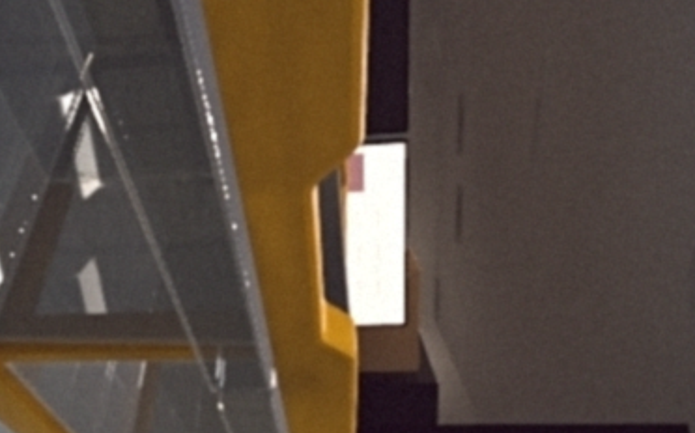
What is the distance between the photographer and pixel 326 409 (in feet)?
0.55

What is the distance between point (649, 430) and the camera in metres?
1.47

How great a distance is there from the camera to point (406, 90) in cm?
164.4

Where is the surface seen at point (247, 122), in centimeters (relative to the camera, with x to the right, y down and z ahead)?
(-1.6, -1.4, 8.8)

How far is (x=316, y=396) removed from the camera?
0.16 meters

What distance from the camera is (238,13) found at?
75 mm

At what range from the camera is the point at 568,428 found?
145.9 centimetres

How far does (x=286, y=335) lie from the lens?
135 mm

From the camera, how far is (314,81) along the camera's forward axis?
0.08 metres

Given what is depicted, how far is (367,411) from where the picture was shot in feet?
6.46
